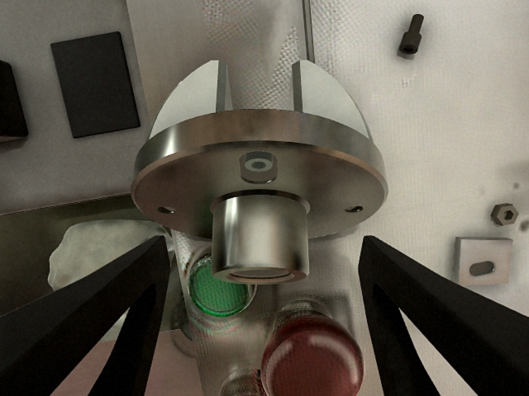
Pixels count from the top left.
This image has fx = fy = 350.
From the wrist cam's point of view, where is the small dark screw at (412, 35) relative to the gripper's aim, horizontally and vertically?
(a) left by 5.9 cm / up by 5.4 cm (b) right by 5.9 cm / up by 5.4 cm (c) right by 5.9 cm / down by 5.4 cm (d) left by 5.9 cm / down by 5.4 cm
(b)
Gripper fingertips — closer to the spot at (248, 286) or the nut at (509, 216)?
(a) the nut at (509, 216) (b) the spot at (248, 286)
(b)
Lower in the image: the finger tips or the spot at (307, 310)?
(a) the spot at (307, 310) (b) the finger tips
(a)
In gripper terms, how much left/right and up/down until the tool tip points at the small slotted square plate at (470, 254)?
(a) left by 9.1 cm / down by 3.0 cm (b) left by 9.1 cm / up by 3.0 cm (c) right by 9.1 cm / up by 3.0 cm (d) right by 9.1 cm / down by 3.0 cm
(d)
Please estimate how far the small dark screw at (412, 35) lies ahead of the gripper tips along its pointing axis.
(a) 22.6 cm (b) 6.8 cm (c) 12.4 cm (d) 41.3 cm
(b)
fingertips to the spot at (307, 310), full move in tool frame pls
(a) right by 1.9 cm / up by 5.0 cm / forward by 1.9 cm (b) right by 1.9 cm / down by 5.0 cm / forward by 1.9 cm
(b)
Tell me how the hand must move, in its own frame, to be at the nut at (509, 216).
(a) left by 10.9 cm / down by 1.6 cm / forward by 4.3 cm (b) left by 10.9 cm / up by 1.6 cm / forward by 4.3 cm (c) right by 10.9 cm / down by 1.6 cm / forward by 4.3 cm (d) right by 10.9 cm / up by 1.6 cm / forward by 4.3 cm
(c)
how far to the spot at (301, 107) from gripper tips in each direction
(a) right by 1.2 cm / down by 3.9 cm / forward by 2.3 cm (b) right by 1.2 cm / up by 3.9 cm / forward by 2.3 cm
(b)
